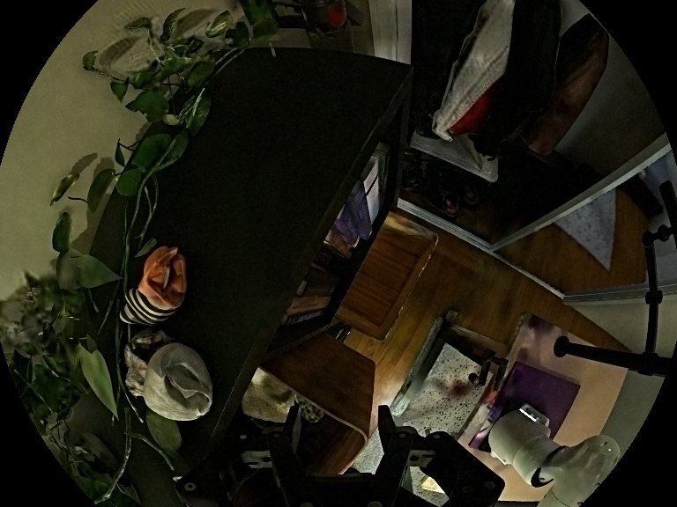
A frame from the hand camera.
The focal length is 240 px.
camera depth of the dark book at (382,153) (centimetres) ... 35
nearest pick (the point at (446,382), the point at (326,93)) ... point at (326,93)
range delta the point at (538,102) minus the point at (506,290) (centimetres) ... -96
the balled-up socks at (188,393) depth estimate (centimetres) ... 17
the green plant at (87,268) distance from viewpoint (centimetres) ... 15
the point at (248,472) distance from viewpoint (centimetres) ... 9
